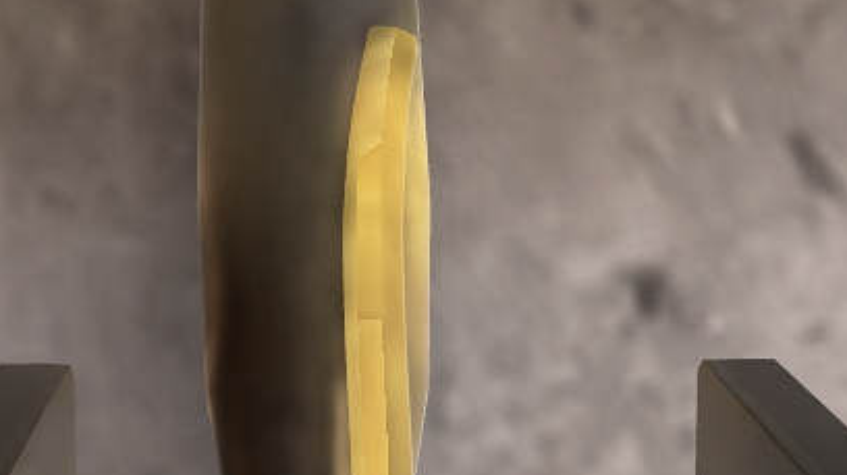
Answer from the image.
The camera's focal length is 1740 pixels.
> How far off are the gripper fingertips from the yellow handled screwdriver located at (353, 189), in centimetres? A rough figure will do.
6
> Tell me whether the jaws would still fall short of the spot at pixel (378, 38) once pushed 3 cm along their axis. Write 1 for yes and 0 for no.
1
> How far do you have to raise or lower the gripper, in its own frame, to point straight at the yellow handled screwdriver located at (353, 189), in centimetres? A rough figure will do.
up by 2
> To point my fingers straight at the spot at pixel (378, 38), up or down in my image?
up
